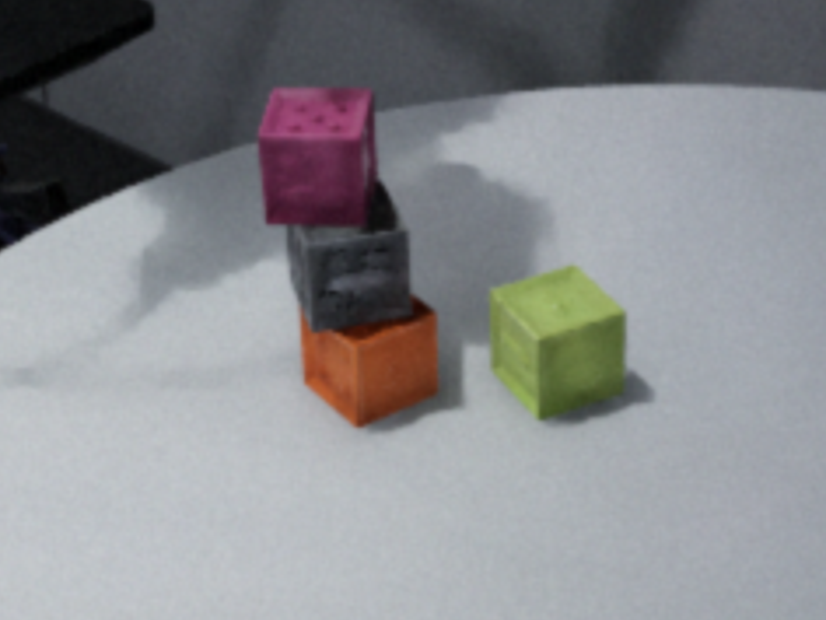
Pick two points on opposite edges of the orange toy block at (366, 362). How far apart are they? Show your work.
True size ~ 7.4 cm
Opposite edges: (304, 368), (437, 356)
Size in pixels = sqrt((437 - 304)**2 + (368 - 356)**2) = 134 px
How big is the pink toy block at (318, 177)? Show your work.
True size ~ 7.5 cm
Opposite edges: (318, 87), (318, 226)
Size in pixels = 226 - 87 = 139 px
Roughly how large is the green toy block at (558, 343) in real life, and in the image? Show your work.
True size ~ 7.2 cm
Opposite edges: (538, 277), (578, 406)
Size in pixels = sqrt((578 - 538)**2 + (406 - 277)**2) = 135 px
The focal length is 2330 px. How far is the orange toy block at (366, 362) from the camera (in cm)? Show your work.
Distance from the camera = focal length * true size / size in pixels = 2330 * 7.4 / 134 = 128.7 cm
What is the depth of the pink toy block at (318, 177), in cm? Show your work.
Distance from the camera = focal length * true size / size in pixels = 2330 * 7.5 / 139 = 125.7 cm
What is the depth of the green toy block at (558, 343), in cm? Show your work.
Distance from the camera = focal length * true size / size in pixels = 2330 * 7.2 / 135 = 124.3 cm
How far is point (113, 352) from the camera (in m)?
1.312
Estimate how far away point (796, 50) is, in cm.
212.9
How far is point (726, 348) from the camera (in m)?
1.278
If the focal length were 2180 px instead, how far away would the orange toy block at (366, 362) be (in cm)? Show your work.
Distance from the camera = focal length * true size / size in pixels = 2180 * 7.4 / 134 = 120.4 cm
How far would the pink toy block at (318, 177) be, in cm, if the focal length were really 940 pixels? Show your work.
Distance from the camera = focal length * true size / size in pixels = 940 * 7.5 / 139 = 50.7 cm
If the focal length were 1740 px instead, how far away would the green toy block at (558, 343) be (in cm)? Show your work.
Distance from the camera = focal length * true size / size in pixels = 1740 * 7.2 / 135 = 92.8 cm
